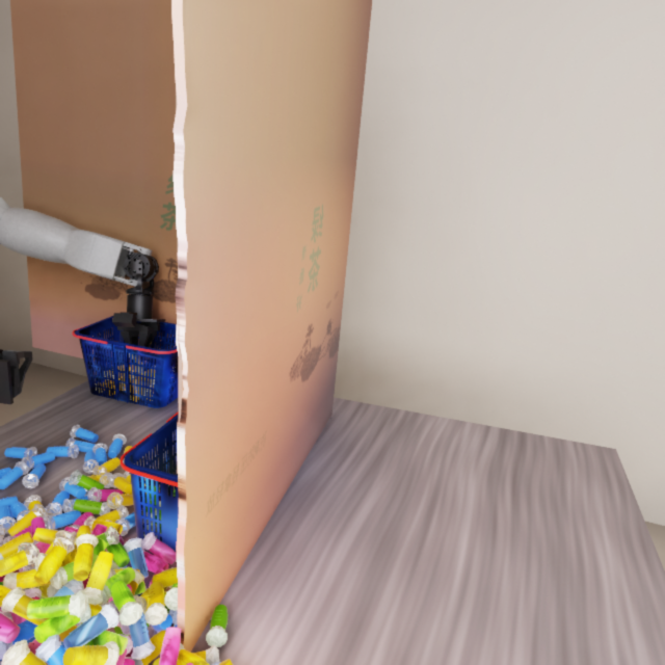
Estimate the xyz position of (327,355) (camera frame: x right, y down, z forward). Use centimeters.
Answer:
(-1.0, 4.9, 119.0)

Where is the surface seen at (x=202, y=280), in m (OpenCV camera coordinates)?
(-0.130, -0.052, 0.562)

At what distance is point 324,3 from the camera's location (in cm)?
80.1

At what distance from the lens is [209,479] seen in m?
0.661

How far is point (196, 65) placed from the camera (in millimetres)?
488

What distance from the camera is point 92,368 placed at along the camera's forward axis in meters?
1.334

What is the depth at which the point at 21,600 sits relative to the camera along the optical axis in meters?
0.604

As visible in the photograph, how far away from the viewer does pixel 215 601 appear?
74.8 centimetres

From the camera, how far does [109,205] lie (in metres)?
1.364

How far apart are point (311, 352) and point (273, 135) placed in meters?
0.452

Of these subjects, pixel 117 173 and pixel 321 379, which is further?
pixel 117 173

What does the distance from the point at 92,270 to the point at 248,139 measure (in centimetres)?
79.6

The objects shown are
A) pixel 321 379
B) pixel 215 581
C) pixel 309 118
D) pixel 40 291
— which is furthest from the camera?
pixel 40 291

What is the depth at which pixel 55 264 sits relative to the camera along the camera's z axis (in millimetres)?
1459

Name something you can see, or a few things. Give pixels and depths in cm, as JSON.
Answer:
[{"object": "green cylinder", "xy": [217, 640], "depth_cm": 69.3}, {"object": "yellow cylinder", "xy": [151, 614], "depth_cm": 65.8}, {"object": "pink cylinder", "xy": [170, 554], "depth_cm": 81.9}, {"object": "blue basket", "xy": [166, 394], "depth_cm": 127.8}]

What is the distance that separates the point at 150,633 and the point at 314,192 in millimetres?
653

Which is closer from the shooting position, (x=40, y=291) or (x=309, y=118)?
(x=309, y=118)

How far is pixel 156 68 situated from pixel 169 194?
27.0cm
